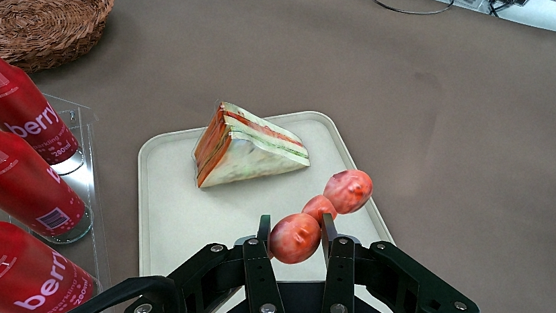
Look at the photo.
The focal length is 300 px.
How far off is the sandwich at pixel [219, 153] from whoever took this picture (cm)? Tell me briefly.
I'd say 31.8 cm.
Taking depth into account, what's the distance between the sandwich at pixel [219, 153] and the meat skewer at pixel [336, 196] (cm)? Tell me briefly.
They're about 15.0 cm apart.
Tell me if the meat skewer at pixel [336, 196] is nearer to the camera than 30 cm.
Yes
Depth-wise, the spot at [294, 232] or the red bottle at pixel [16, 189]: which comes first? Tell me briefly.
The spot at [294, 232] is in front.
Does the spot at [555, 136] sit beyond the 100 cm mark from the camera?
No
